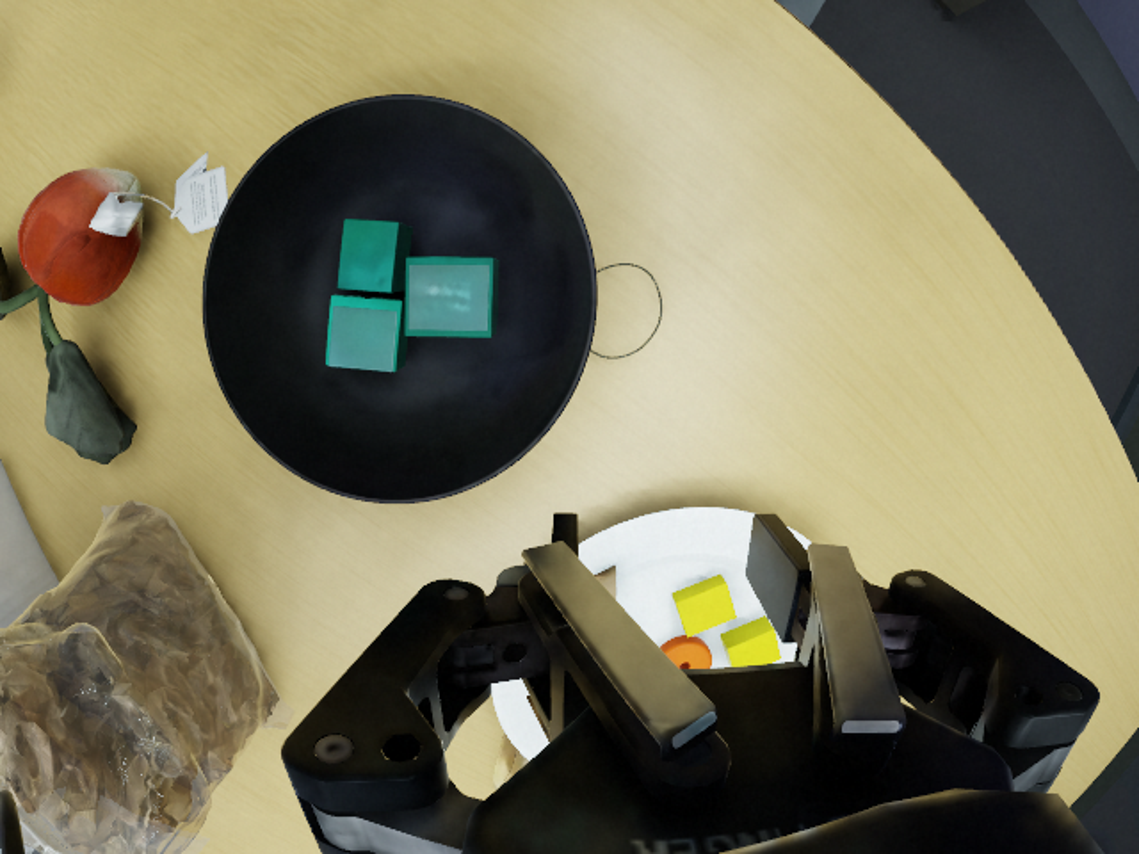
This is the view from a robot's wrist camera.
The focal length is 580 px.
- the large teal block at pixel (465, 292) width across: 1.7 inches
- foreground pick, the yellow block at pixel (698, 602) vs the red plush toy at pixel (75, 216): the red plush toy
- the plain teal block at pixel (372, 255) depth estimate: 9.4 inches
